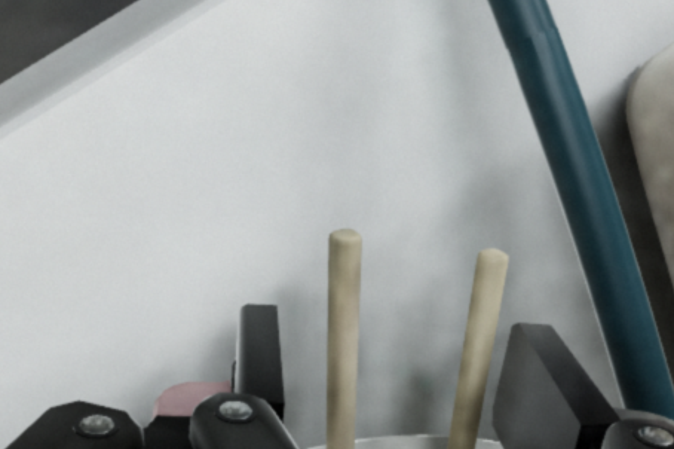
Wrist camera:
Input: Is the surface at (456, 152) positioned to the left or right of the gripper in this frame?
Output: right
Input: Give the along-axis distance from the fingertip plane to the surface at (456, 152). (Unit: cm)
Output: about 3.4 cm
